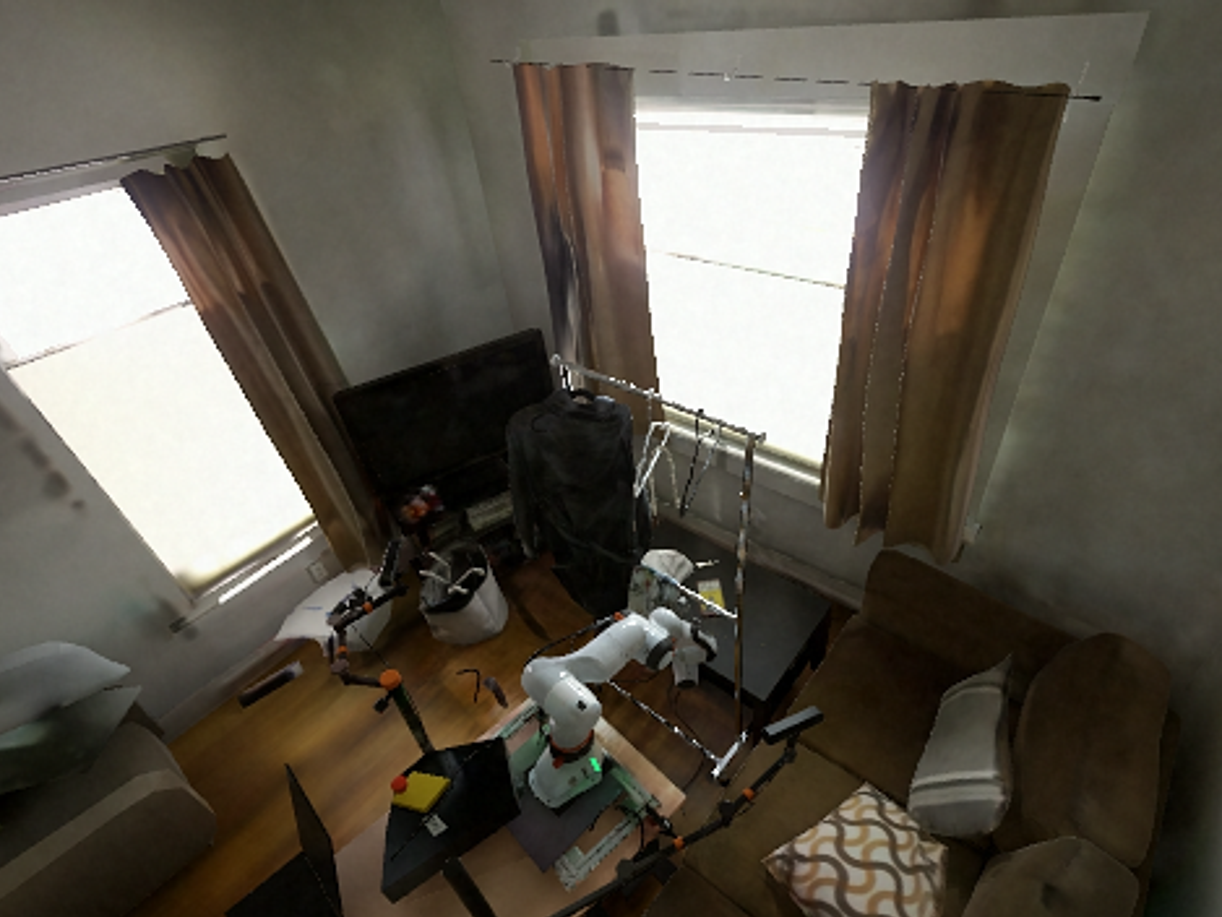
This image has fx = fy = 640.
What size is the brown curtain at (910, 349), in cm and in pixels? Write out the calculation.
Actual size ≈ 155.2 cm
Edges: (869, 536), (971, 81)
Apparent size = √((971 - 869)² + (536 - 81)²) = 466 px
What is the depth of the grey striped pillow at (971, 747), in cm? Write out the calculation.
Actual size ≈ 56.3 cm
Edges: (950, 835), (991, 670)
Apparent size = √((991 - 950)² + (835 - 670)²) = 170 px
Distance from the camera = focal length × actual size / apparent size = 640 × 56.3 / 170 = 212.0 cm
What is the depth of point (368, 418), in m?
2.866
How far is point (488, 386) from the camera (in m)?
3.099
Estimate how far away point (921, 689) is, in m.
2.366
